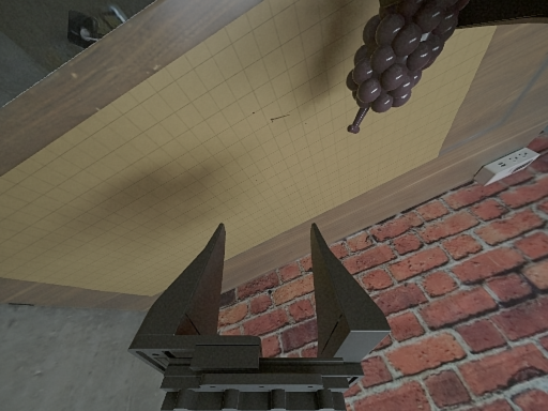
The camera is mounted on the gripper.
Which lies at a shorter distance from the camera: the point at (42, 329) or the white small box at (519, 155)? the point at (42, 329)
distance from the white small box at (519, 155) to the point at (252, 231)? about 90.6 cm
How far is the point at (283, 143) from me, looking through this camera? about 30.7 cm
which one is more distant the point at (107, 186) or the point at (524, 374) the point at (524, 374)
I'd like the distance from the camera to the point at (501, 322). about 47.2 cm
